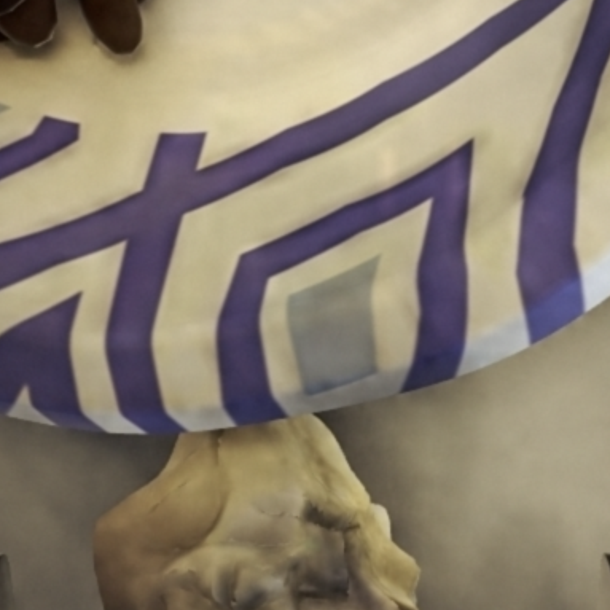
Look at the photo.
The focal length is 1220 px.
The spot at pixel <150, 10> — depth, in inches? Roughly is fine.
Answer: 6 in.
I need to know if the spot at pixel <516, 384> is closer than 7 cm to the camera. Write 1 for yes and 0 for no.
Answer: 0
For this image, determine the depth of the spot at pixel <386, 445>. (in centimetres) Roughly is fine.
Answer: 16 cm.
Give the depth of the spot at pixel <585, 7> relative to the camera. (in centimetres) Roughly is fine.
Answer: 11 cm.
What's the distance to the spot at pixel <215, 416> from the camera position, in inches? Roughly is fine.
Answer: 5 in.
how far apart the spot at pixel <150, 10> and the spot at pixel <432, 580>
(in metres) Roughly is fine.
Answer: 0.09 m.
